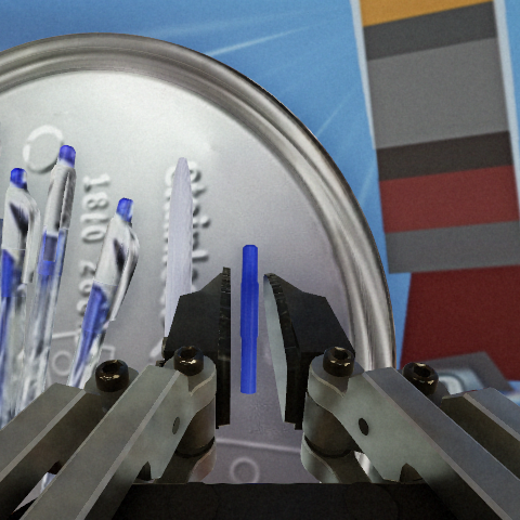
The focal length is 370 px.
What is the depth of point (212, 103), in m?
0.15
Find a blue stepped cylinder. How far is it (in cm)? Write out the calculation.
Pixel: (247, 361)
Edges: (249, 244), (249, 394)
Size in pixels = 394 - 244 = 150 px
True size: about 5.6 cm
Depth = focal length * true size / size in pixels = 370 * 5.6 / 150 = 13.8 cm
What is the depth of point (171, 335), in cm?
8.1
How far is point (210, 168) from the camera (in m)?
0.15
